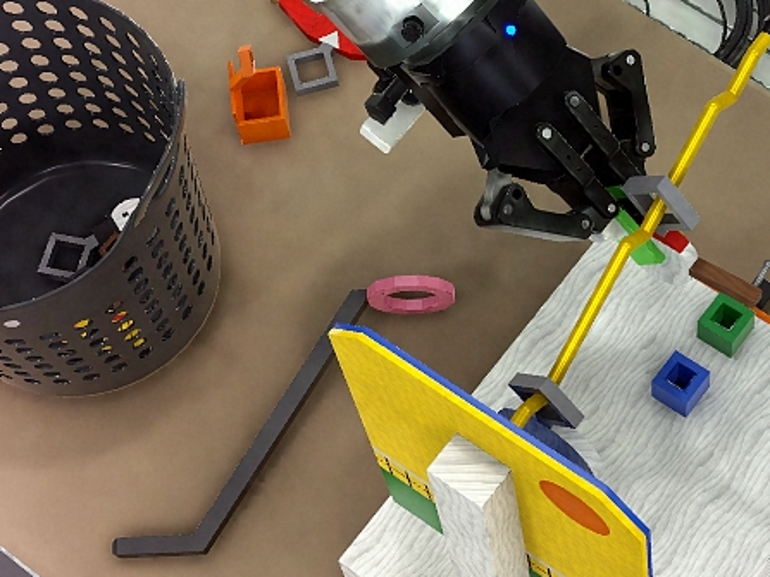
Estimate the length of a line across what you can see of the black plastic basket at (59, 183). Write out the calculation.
Real size ≈ 26.5 cm
Edges: (110, 5), (110, 392)
Apparent size = 392 - 5 = 387 px
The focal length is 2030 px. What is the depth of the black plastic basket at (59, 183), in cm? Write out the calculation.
Depth = focal length × real size / apparent size = 2030 × 26.5 / 387 = 139.0 cm
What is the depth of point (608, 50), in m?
1.53
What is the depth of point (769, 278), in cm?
144.7
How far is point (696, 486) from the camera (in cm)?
132.5
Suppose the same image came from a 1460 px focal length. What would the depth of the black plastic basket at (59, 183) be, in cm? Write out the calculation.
Depth = focal length × real size / apparent size = 1460 × 26.5 / 387 = 100.0 cm
